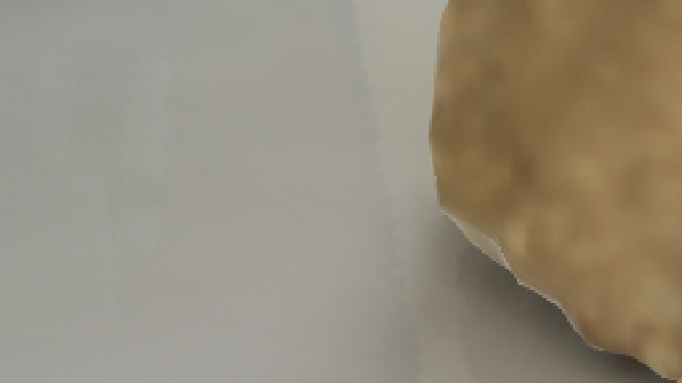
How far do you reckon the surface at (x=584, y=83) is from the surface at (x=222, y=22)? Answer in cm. 18.7
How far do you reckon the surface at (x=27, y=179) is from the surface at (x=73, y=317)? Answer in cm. 6.7
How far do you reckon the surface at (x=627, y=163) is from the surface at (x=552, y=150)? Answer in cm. 1.3
